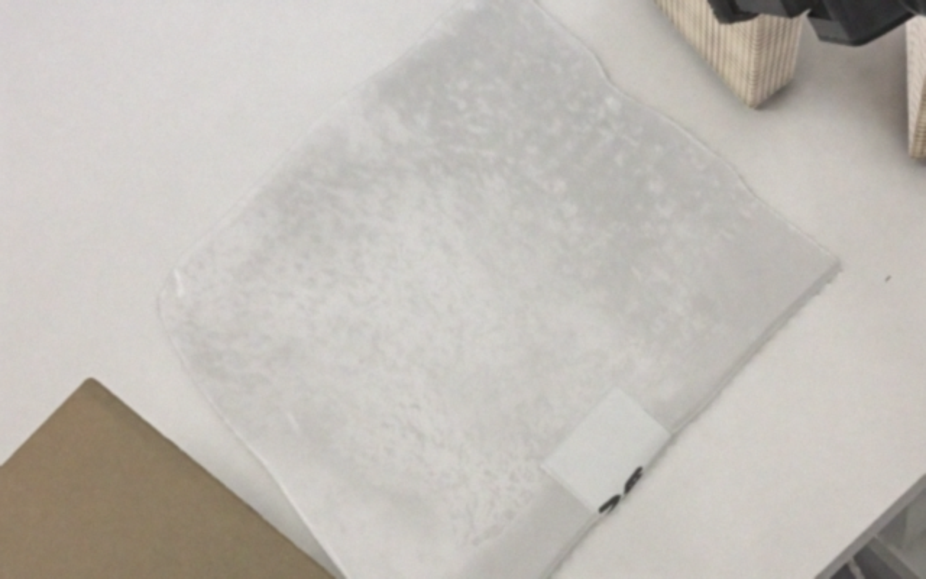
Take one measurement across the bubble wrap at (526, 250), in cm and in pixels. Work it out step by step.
True size ≈ 24.6 cm
Edge pixels: (285, 495), (661, 114)
Apparent size = √((661 - 285)² + (495 - 114)²) = 535 px
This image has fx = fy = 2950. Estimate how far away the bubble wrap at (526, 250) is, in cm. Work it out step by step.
Distance from the camera = focal length · true size / apparent size = 2950 · 24.6 / 535 = 135.6 cm
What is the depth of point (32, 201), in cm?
135.7
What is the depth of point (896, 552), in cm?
200.1
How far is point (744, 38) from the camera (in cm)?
129.6
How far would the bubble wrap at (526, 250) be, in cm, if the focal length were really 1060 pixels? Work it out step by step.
Distance from the camera = focal length · true size / apparent size = 1060 · 24.6 / 535 = 48.7 cm
